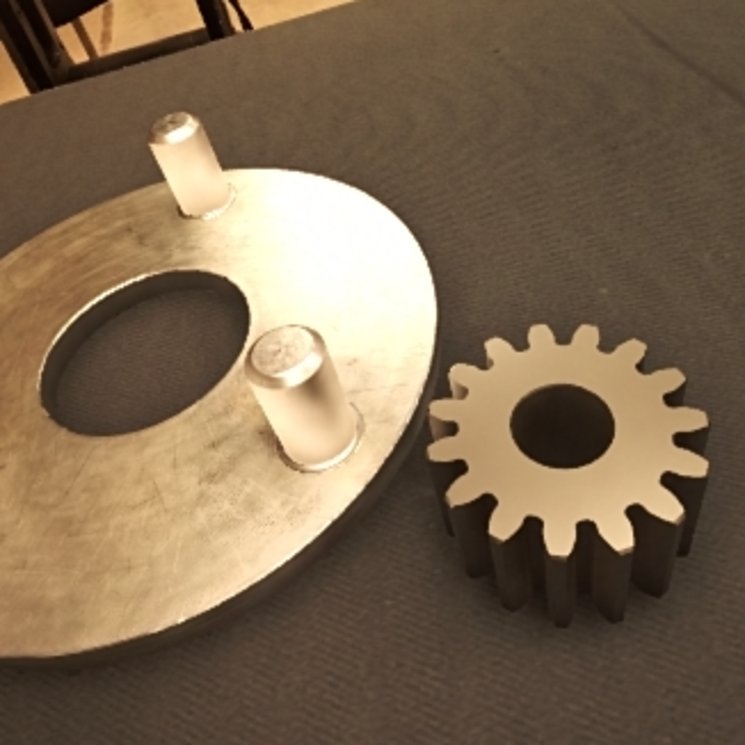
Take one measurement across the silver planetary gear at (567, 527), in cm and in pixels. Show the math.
Physical span ≈ 4.4 cm
Opposite edges: (567, 345), (567, 628)
Span in the image = 628 - 345 = 283 px
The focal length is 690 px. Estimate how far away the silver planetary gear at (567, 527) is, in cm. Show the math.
Distance from the camera = focal length * physical span / span in the image = 690 * 4.4 / 283 = 10.7 cm
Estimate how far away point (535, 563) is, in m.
0.11
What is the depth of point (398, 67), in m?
0.25
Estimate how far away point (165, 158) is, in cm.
18.0
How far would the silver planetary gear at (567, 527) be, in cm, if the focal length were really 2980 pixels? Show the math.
Distance from the camera = focal length * physical span / span in the image = 2980 * 4.4 / 283 = 46.3 cm
